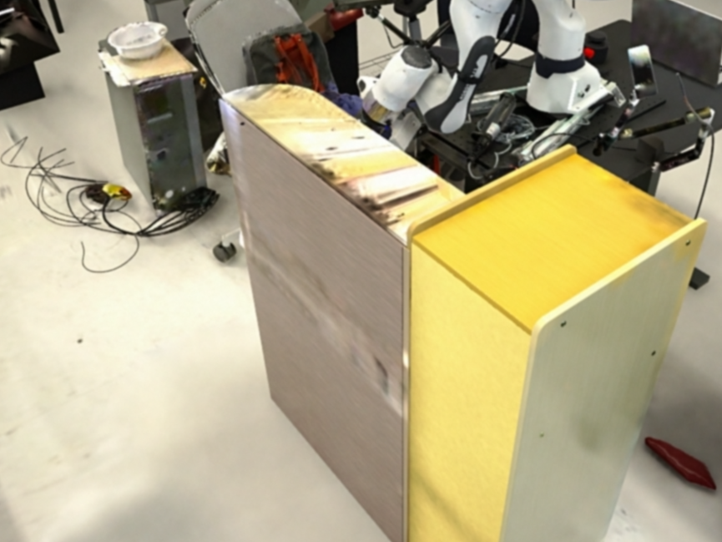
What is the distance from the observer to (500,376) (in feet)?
3.852

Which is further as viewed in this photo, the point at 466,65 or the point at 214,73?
the point at 214,73

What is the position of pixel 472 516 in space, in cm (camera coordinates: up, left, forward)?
(-46.7, -21.3, 147.4)

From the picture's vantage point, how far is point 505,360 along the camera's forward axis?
3.751 ft

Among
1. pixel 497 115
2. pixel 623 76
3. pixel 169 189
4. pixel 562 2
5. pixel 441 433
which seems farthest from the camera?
pixel 169 189

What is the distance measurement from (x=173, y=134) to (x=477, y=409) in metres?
1.871

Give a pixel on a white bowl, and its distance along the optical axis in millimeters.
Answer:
(143, 37), 2832 millimeters

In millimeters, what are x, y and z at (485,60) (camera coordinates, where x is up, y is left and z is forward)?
(437, -259, 1590)

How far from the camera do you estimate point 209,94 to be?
3023 mm

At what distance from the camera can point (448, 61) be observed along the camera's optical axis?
105.45 inches

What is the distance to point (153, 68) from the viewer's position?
269.7 cm

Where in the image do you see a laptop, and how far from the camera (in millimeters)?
(670, 34), 2163 millimeters

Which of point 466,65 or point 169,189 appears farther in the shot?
point 169,189

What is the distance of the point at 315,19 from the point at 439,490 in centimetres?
190.4

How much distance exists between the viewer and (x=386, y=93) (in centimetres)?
168.4

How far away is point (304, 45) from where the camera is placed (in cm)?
243.2

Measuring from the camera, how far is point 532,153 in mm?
1816

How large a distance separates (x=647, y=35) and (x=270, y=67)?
3.710ft

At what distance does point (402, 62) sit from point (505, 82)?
0.669m
